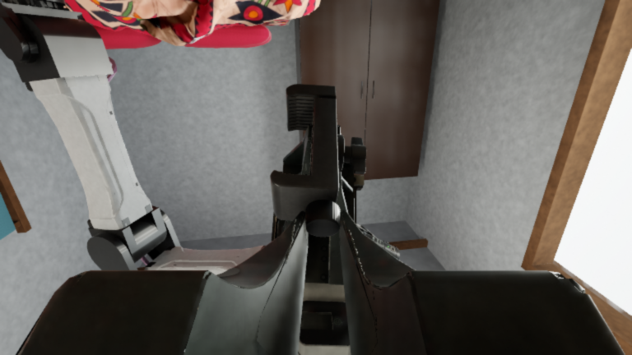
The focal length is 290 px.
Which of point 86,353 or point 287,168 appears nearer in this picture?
point 86,353

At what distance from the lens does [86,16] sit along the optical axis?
2.140ft

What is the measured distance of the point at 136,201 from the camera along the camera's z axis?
41.1 centimetres

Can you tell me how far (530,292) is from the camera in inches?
1.26

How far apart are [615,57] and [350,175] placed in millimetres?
1789

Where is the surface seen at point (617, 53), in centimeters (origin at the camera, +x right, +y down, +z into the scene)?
(135.9, -56.2, 131.4)

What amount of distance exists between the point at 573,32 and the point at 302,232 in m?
1.98

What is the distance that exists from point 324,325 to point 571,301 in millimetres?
230

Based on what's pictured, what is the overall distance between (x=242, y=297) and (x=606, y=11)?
1928mm

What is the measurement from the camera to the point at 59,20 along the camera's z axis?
32.7 centimetres

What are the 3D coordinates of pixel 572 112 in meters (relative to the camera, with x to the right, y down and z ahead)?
(1.280, -0.327, 1.455)

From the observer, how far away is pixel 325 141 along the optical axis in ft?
0.51

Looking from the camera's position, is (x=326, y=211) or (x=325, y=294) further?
(x=325, y=294)

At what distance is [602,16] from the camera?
1.29 m

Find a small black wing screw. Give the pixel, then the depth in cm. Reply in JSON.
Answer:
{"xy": [352, 154], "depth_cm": 16.6}

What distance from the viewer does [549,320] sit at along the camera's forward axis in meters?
0.03

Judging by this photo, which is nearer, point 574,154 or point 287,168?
point 287,168

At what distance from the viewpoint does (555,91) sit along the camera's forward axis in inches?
60.96

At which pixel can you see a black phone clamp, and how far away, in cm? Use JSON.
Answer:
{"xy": [327, 156], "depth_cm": 14.8}
